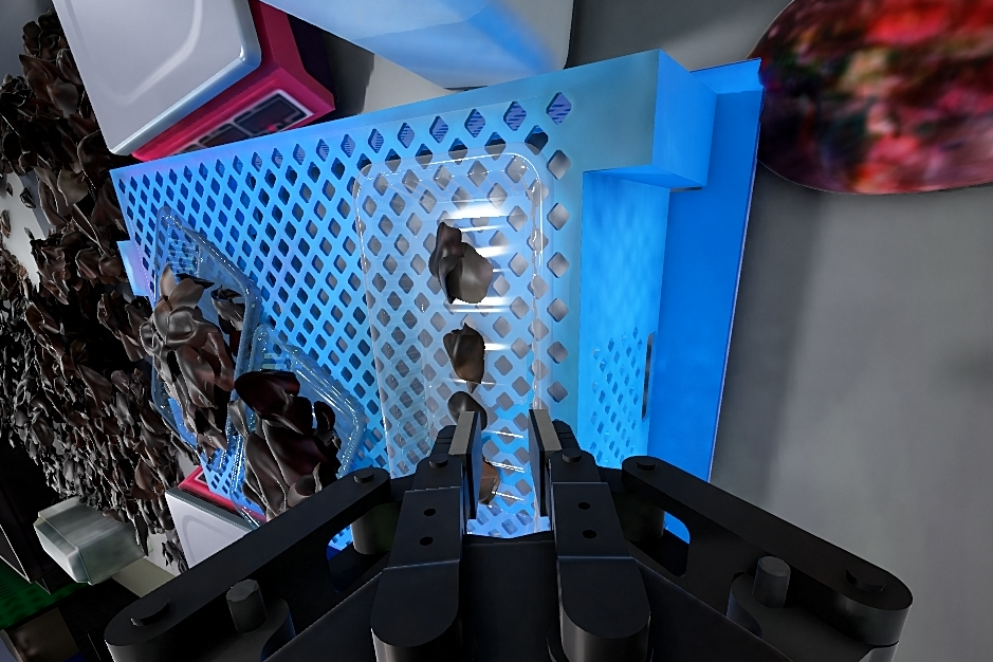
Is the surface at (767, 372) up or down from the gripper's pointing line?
Down.
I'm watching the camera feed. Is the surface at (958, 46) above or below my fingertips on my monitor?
Above.
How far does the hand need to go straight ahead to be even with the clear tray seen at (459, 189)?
12.3 cm.
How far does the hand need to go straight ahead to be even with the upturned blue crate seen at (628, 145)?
8.3 cm.
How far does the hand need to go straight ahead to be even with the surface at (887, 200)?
16.4 cm.
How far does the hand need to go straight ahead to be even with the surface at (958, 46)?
12.1 cm.
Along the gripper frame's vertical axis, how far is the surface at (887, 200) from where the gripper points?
Up 9.5 cm.
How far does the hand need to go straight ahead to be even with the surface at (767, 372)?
19.1 cm.
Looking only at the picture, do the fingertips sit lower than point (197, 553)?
No.
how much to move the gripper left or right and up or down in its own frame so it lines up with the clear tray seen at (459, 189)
Left 2.3 cm and up 9.6 cm.
